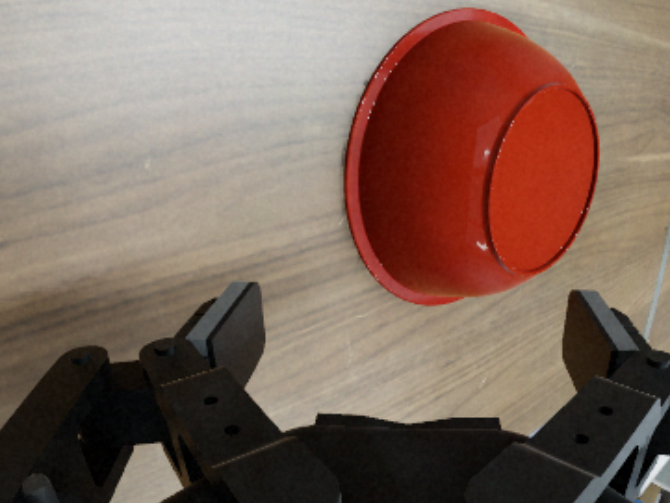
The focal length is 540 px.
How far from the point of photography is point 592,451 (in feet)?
0.209

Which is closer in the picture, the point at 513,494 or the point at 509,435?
the point at 513,494

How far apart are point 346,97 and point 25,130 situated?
0.130 meters

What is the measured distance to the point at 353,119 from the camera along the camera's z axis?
0.751 ft

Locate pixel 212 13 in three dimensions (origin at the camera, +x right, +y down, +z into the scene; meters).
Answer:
(-0.047, -0.085, 0.181)

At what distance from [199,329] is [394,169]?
0.130m

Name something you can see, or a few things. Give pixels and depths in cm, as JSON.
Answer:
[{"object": "bowl", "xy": [457, 169], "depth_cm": 21.3}]

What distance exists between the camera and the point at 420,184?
22.0 centimetres

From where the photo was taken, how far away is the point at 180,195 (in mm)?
196

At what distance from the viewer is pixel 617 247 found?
16.92 inches

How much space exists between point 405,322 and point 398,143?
0.108 metres

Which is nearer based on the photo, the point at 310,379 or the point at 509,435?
the point at 509,435

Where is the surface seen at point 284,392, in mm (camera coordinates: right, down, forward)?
(-25, 67, 253)

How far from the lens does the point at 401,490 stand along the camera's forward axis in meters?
0.069

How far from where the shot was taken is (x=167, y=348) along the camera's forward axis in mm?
106

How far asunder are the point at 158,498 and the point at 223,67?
0.187 m

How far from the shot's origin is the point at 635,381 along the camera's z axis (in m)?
0.087
